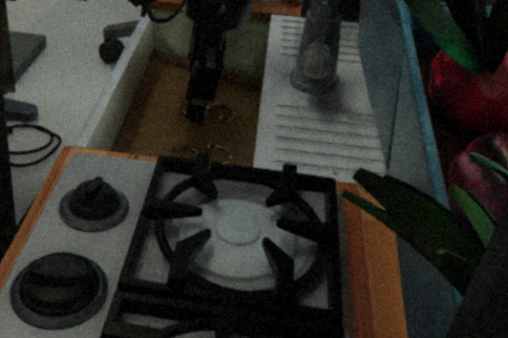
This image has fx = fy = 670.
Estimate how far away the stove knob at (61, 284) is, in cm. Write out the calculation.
Physical size ≈ 4.9 cm
Edges: (19, 284), (99, 284)
Size in the image = 99 - 19 = 80 px
Depth = focal length × physical size / size in the image = 670 × 4.9 / 80 = 41.0 cm
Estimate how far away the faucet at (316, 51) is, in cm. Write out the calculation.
Physical size ≈ 6.3 cm
Edges: (316, 10), (316, 78)
Size in the image = 78 - 10 = 68 px
Depth = focal length × physical size / size in the image = 670 × 6.3 / 68 = 62.1 cm
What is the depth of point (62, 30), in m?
2.092
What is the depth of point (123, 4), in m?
2.287
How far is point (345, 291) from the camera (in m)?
0.429
